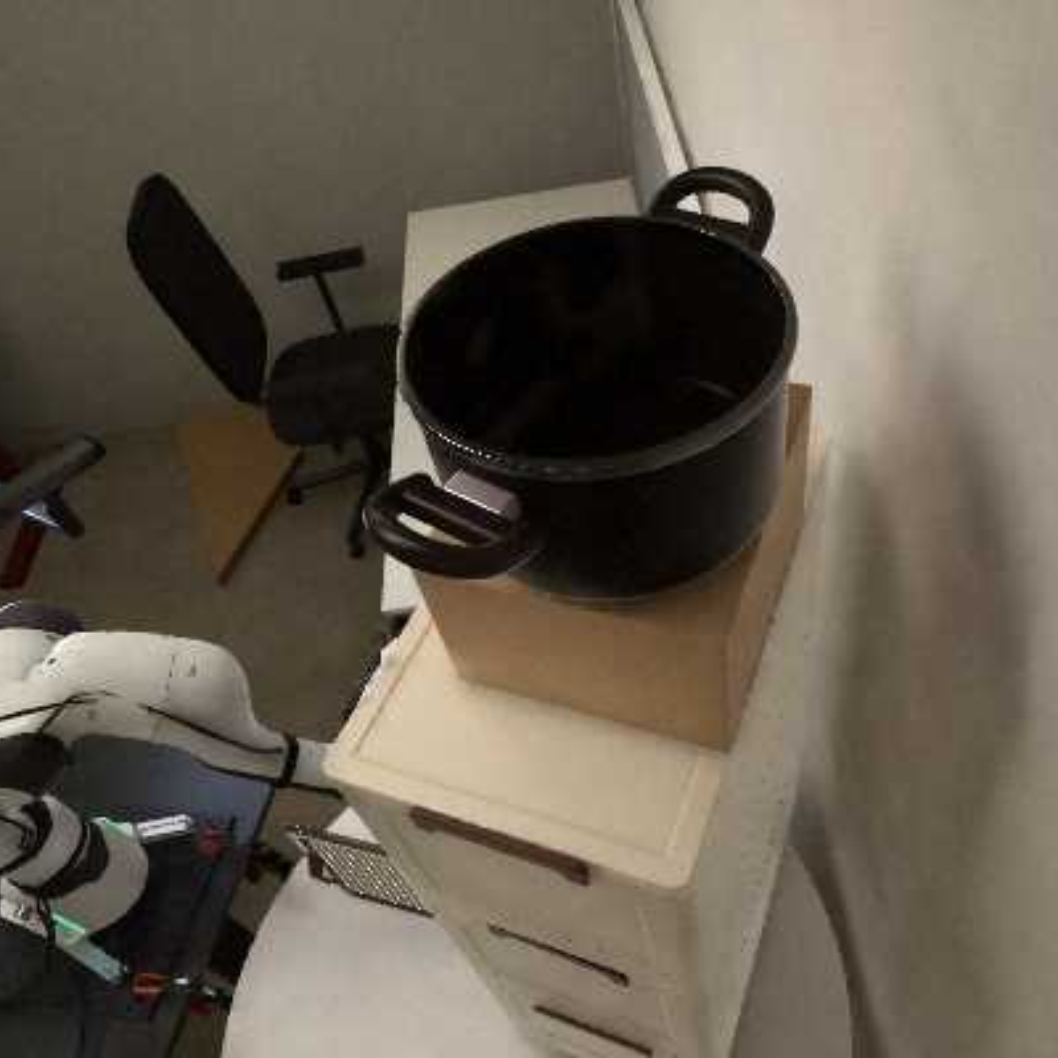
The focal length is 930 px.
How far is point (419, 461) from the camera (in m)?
2.128
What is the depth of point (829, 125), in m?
0.849
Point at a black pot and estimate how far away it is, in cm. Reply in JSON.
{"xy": [540, 427], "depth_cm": 71.3}
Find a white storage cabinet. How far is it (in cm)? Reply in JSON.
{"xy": [638, 974], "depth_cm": 83.1}
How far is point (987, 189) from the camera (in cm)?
54.9
